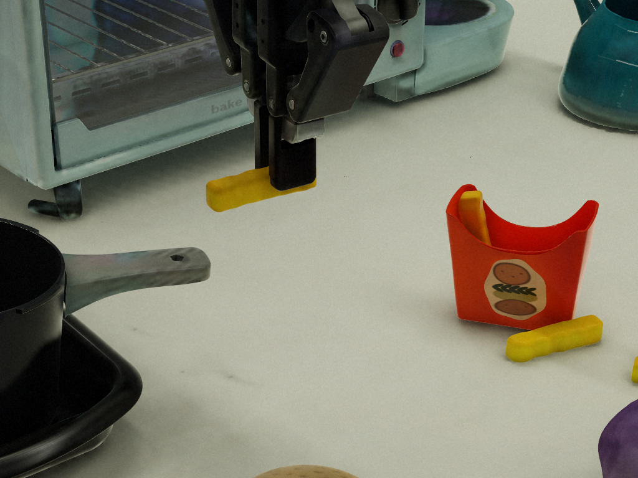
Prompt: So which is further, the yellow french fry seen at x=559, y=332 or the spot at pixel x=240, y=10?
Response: The yellow french fry seen at x=559, y=332.

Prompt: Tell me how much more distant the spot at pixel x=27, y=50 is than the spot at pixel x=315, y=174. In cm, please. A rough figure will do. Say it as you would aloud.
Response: Sixteen centimetres.

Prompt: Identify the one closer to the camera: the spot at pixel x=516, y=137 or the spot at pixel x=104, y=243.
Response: The spot at pixel x=104, y=243.

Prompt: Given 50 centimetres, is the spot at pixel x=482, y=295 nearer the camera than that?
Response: No.

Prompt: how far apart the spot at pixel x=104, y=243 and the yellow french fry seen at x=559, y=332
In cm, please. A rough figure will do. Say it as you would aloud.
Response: Twenty-eight centimetres.

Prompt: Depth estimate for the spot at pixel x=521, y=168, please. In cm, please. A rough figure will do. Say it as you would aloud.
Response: Ninety-five centimetres.

